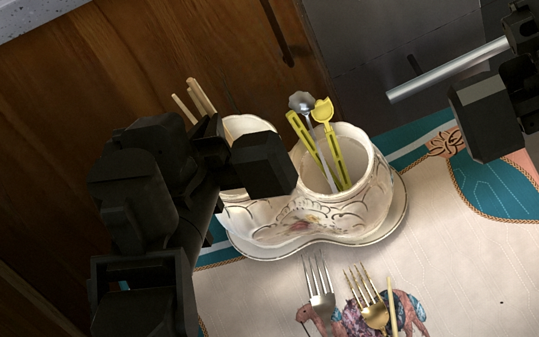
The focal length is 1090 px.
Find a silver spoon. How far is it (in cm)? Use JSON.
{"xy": [298, 100], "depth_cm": 106.2}
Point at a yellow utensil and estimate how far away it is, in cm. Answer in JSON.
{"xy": [306, 136], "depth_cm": 107.9}
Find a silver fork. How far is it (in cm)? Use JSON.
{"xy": [327, 299], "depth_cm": 113.1}
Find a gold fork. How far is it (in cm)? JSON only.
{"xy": [372, 313], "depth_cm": 111.0}
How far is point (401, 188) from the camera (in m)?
1.153
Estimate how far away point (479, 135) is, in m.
0.792
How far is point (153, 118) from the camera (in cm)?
92.1
